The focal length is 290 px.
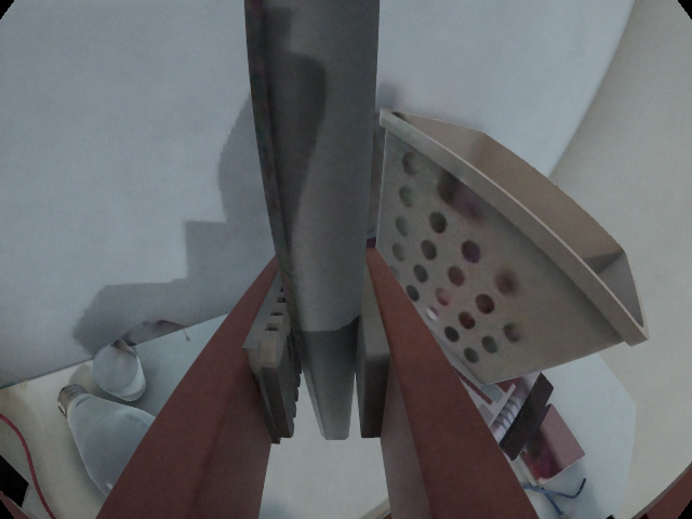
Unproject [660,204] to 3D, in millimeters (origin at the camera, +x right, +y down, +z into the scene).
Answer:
(885, -154, 458)

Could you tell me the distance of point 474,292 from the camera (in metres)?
0.159

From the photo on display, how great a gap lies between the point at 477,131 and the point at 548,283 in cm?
19.0

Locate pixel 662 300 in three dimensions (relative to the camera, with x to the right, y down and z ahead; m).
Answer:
(0.950, 0.122, 0.489)

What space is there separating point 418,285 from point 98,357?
217 mm

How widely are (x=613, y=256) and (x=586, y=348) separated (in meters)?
0.149

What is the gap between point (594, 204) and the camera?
63.2 cm

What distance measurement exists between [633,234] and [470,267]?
2.841 ft

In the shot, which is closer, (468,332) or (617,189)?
(468,332)

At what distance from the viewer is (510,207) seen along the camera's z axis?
0.380ft

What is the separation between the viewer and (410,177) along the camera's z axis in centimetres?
16.3

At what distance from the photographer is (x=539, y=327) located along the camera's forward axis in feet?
0.418

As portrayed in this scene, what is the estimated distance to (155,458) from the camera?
1.6cm

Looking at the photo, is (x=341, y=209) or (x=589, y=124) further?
(x=589, y=124)

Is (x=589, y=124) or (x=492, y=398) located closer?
(x=492, y=398)

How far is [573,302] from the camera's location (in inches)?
4.18

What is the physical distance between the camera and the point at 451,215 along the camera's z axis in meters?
0.151
